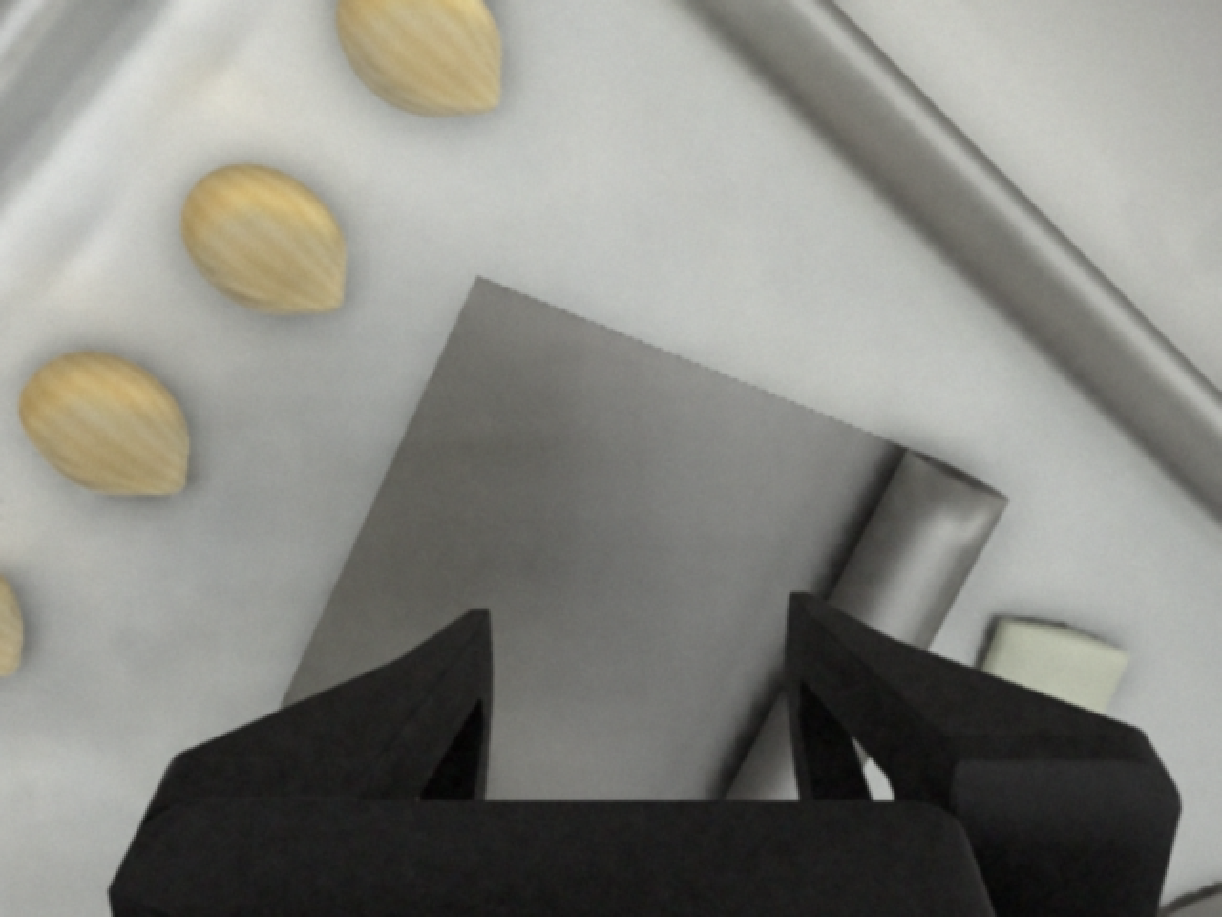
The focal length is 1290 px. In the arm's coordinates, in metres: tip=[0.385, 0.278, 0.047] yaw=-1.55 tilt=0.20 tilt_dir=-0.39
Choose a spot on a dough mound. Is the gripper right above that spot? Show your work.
Dough mound: at (144, 451)
Where the gripper would land: (591, 458)
Error right in the image ≈ -0.095 m
Error up in the image ≈ 0.007 m
Image right, in the arm's axes = (cos(yaw), sin(yaw)) = (cos(-1.55), sin(-1.55)) = (0.021, -1.000)
Image up, in the arm's axes = (-sin(yaw), cos(yaw)) = (1.000, 0.021)
Move = error right × image right + error up × image up = -0.095 × (0.021, -1.000) + 0.007 × (1.000, 0.021) = (0.005, 0.095) m
Target = tip + move = (0.385, 0.278) + (0.005, 0.095) = (0.390, 0.373) m
Distance to move = √(0.005² + 0.095²) = 0.095 m
Lined up (within 0.02 m)? 0.095 ≥ 0.02, so no
